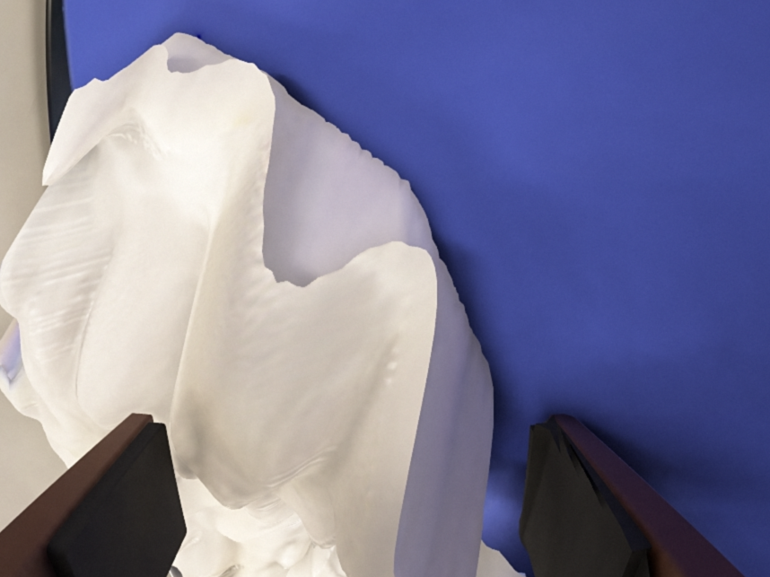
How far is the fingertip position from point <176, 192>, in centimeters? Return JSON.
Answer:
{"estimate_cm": 6.2}
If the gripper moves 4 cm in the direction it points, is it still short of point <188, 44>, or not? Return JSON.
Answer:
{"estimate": false}
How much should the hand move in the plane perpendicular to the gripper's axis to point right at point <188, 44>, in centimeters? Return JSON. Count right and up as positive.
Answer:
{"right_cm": -3.2, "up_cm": 8.2}
